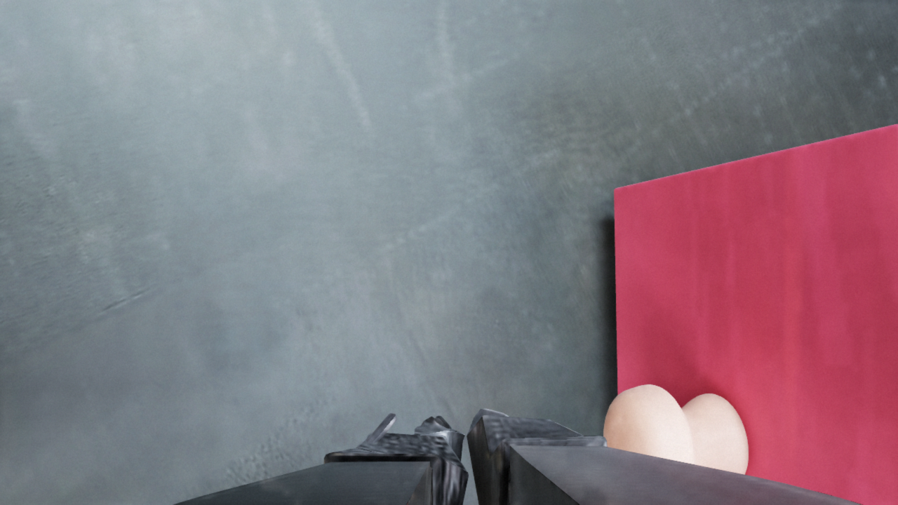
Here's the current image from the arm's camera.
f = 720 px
Q1. How much farther forward along the gripper's axis is the point at (x=0, y=498) than the fingertips? Roughly is fine.
A1. ~4 cm

Q2. How far in the gripper's pointing direction does the point at (x=473, y=416) lie beyond the fingertips? Roughly is fine.
A2. ~7 cm

Q3. Find the offset of the point at (x=896, y=54) from the fingertip point, expressed in the gripper frame. Roughly is fine.
A3. 14 cm right; 6 cm up; 13 cm forward

Q4. Right or left: which way to slide the gripper toward the point at (x=0, y=498)?
A4. left

Q5. Which direction along the image's vertical axis must the gripper shift to point at the point at (x=0, y=498)?
A5. down

